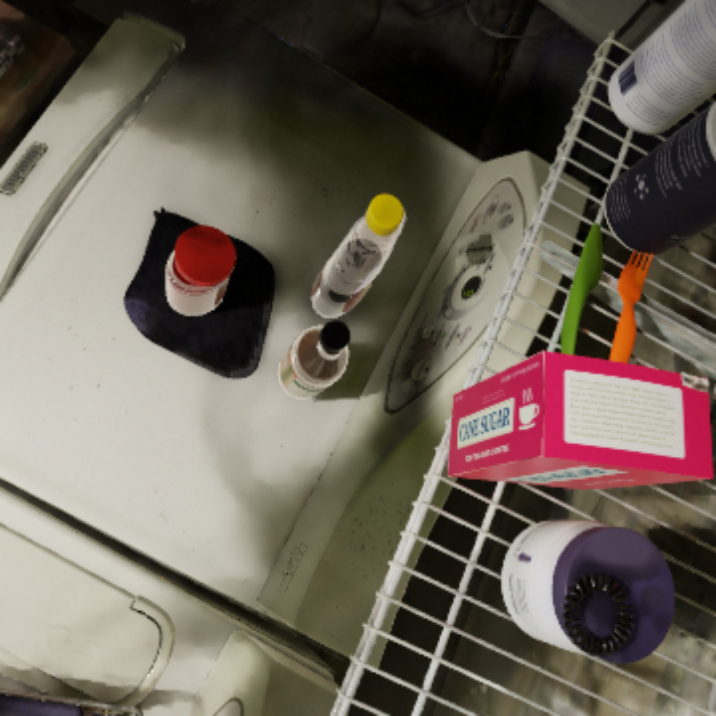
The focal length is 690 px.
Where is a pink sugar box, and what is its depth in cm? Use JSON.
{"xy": [617, 416], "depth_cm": 42.9}
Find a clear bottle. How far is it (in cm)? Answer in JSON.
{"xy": [349, 285], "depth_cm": 77.5}
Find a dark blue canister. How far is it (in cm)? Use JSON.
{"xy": [661, 207], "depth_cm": 57.6}
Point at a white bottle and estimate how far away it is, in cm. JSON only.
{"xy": [691, 68], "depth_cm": 58.4}
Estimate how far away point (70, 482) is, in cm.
77.5
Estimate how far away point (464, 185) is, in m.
0.972
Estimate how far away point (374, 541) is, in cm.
76.6
